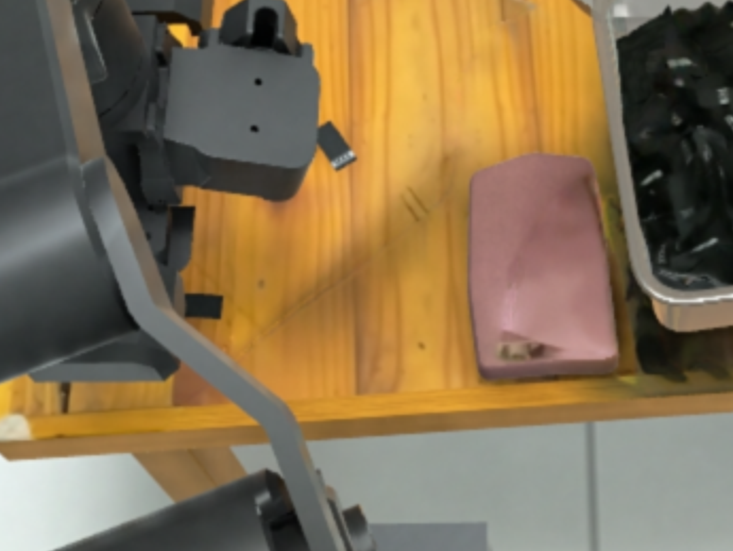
Input: Need depth of the pink block @ (527,228) from the camera. (in centimeters)
Output: around 72.2 centimeters
Input: What's the distance between pixel (122,115) and the pink block @ (527,228), in centimeters?
Output: around 24.0 centimeters
Input: Where along the depth axis is pixel (122,115), counting from the camera, in centimeters?
Output: around 54.9 centimeters
Input: Distance of pixel (166,120) from the lens, in centimeters?
Output: around 56.6 centimeters
Input: Which is closer to the camera if you compare pixel (185,58) and pixel (532,360)?
Output: pixel (185,58)
Input: Is pixel (96,362) more in the foreground than pixel (88,5)? Return a boolean.
Output: false
Input: Could you estimate how far pixel (18,211) is from the camera, in centimeters?
Output: around 30.9 centimeters
